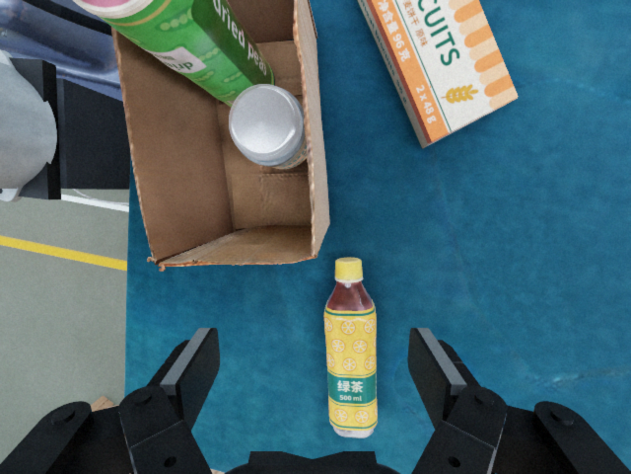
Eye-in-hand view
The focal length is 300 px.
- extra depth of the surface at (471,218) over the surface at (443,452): 28 cm
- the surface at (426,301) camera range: 37 cm
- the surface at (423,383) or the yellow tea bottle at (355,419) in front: the surface at (423,383)
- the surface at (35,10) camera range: 38 cm
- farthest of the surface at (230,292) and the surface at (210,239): the surface at (230,292)
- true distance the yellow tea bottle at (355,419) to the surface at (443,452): 31 cm
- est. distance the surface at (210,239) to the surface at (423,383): 26 cm
